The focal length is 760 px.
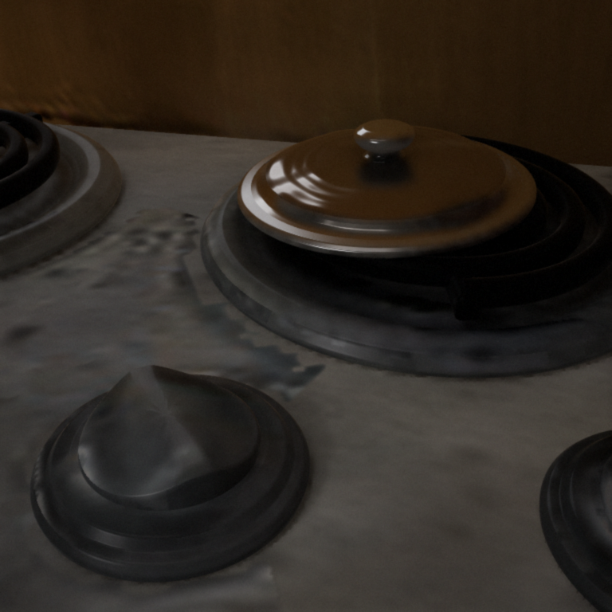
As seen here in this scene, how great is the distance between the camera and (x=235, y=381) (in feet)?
0.523

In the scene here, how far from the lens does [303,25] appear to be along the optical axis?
265 millimetres

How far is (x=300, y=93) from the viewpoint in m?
0.278

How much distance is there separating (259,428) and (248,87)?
17.4cm

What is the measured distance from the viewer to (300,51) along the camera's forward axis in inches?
10.62

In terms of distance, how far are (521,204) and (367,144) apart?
4.3cm

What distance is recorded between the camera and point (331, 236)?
0.184 m

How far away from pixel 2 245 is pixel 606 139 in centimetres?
20.3

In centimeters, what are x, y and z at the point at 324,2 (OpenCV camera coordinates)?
(0.6, -10.4, 26.0)

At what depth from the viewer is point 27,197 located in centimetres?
23.5

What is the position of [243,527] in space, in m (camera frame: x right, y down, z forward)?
(-0.010, 0.037, 0.126)

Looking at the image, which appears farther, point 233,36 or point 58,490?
point 233,36

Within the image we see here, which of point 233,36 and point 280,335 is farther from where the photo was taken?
point 233,36

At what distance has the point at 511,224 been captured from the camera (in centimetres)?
18.7

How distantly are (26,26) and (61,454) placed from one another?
0.673ft

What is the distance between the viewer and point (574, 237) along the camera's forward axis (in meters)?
0.192

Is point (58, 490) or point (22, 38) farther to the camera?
point (22, 38)

